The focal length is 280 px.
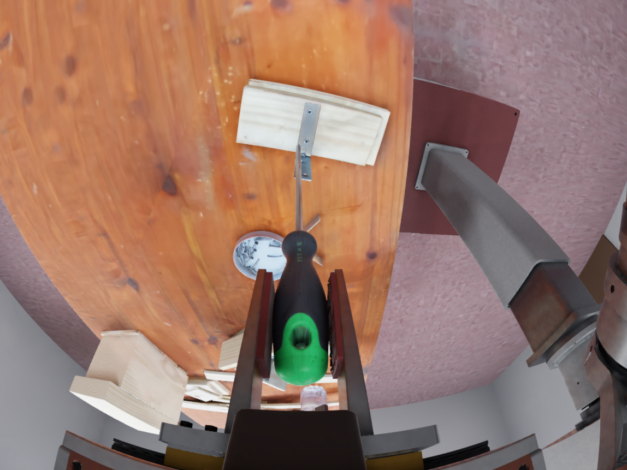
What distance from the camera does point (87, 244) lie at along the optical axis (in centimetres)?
41.3

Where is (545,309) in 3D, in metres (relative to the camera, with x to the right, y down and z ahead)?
(0.417, 0.132, 0.362)

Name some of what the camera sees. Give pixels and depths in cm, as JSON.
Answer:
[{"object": "small pine board", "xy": [337, 134], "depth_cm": 29.4}, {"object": "large wooden box", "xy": [125, 366], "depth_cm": 50.2}, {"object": "white screw bowl", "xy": [264, 250], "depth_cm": 43.0}]

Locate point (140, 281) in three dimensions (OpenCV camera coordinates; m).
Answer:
(-0.347, 0.094, 0.473)

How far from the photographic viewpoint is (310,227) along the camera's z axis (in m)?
0.388

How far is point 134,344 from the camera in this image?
1.819 ft

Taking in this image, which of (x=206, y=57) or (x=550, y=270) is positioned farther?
(x=550, y=270)

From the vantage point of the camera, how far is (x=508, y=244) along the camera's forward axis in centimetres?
47.6

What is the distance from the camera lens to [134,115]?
288mm

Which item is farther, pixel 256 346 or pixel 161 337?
pixel 161 337

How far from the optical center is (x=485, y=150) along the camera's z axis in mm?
849

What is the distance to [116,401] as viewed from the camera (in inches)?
16.80

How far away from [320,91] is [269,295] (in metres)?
0.263

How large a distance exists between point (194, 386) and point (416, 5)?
5.271 ft

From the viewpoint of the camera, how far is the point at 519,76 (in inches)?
36.31

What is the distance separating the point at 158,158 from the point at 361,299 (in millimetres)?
425

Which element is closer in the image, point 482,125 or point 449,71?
point 482,125

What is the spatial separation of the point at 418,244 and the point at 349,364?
1556 mm
